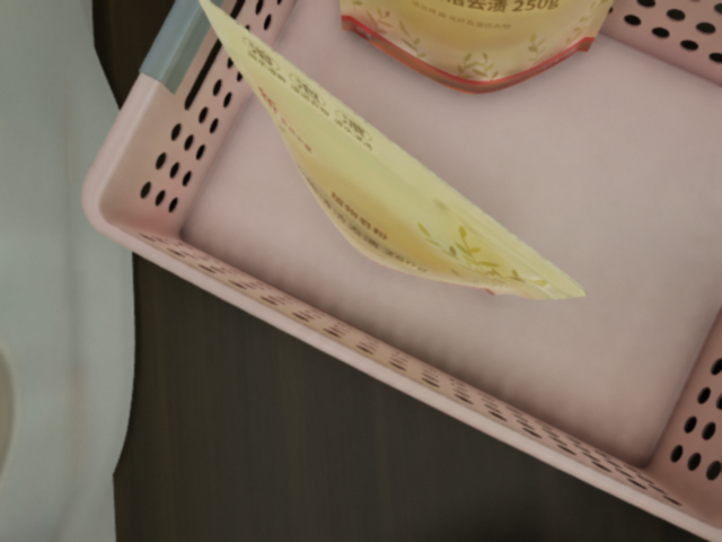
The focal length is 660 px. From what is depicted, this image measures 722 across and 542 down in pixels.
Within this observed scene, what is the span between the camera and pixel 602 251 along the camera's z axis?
0.333 meters

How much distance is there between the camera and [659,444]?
0.322 m

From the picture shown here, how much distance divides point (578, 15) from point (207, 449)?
27.2 centimetres

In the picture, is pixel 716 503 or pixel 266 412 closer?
pixel 716 503

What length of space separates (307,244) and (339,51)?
0.341 feet

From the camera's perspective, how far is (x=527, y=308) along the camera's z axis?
0.332 m

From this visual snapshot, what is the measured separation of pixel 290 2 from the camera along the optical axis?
34.7 centimetres

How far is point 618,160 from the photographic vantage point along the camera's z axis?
0.336 metres

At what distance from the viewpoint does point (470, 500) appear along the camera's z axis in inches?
12.93

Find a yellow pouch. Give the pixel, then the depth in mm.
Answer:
(404, 221), 228 mm

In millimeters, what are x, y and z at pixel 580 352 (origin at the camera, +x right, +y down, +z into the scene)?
(109, 41, 329)

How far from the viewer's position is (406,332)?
335mm

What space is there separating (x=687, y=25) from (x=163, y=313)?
0.958 feet

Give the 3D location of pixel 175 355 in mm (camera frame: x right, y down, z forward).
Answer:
(-96, 44, 344)

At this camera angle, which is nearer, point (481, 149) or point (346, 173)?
point (346, 173)

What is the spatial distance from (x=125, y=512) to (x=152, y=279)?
120mm

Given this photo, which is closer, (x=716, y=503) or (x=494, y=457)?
(x=716, y=503)

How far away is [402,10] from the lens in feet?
0.966
